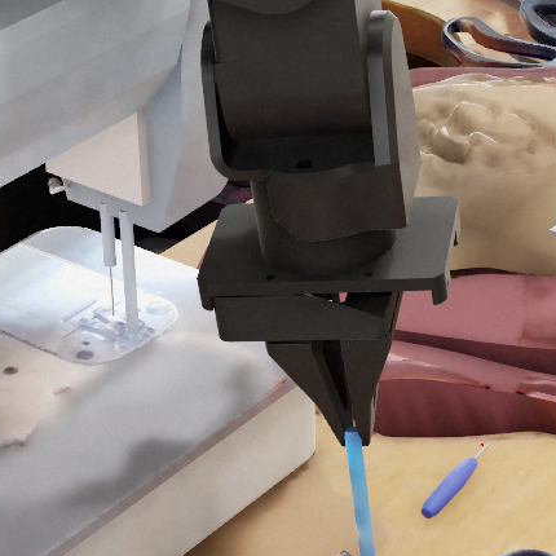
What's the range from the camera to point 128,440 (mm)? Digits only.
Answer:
1004
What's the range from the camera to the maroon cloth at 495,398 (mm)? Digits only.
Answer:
1130
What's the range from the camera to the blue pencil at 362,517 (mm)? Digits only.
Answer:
996
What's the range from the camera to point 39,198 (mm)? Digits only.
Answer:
1814
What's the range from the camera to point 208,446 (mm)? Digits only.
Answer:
1007
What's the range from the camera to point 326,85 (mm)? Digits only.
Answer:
878
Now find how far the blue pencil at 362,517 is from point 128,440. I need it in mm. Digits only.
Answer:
108
